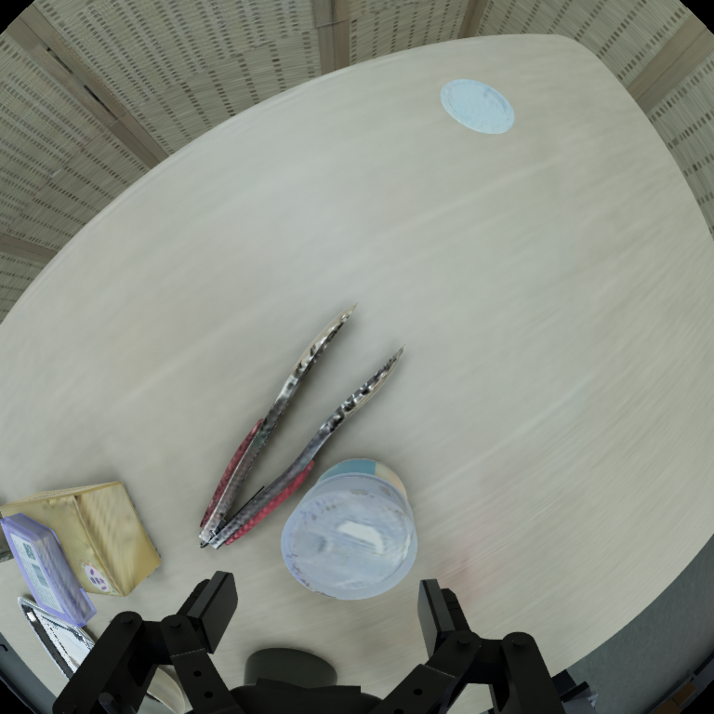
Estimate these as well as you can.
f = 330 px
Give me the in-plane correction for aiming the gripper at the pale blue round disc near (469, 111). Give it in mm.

right 120 and up 339

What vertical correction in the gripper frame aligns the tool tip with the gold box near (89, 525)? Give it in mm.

down 19

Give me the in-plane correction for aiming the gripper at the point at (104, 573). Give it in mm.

left 182 and down 59

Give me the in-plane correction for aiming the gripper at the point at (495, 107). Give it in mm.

right 149 and up 352

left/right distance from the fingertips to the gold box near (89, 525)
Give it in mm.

left 188

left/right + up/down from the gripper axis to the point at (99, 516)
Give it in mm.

left 189 and down 17

